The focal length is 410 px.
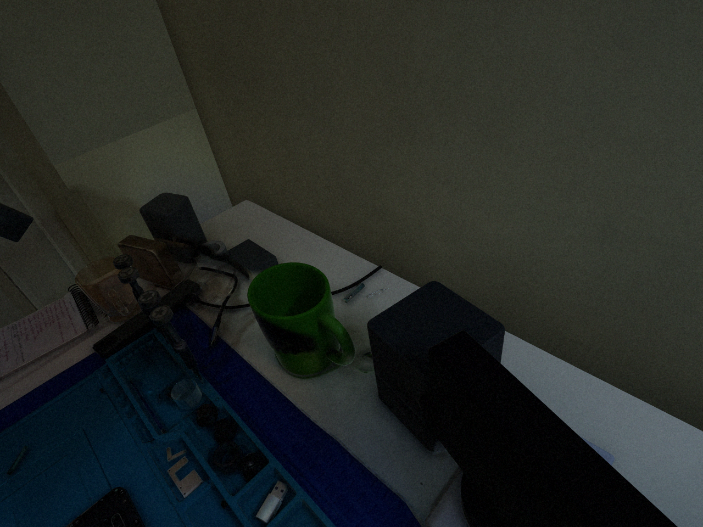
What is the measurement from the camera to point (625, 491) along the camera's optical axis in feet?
0.63

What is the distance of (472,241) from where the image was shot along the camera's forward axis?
0.48 metres

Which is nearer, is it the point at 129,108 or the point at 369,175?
the point at 369,175

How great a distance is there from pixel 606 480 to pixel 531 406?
0.151ft

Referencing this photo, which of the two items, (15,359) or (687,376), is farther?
(15,359)

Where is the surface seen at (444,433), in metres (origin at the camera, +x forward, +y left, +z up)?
(0.312, -0.070, -0.128)

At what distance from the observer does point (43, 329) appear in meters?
0.58

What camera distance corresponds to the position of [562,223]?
0.39m

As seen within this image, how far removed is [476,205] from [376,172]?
13.8cm

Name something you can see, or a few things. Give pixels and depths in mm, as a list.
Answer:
- green container [299, 303]: 502 mm
- spiral notepad [44, 329]: 582 mm
- metal shield plate [188, 486]: 375 mm
- brown block [157, 254]: 579 mm

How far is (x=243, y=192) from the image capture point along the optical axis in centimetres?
80.5

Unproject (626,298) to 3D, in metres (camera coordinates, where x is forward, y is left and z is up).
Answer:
(0.389, -0.258, -0.033)

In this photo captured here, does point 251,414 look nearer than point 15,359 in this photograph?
Yes

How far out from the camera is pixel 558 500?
201 millimetres

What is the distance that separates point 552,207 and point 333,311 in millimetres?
238

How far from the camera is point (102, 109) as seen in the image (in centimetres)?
64.0

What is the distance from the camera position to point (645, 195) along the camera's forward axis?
33.0cm

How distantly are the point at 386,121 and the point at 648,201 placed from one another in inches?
10.41
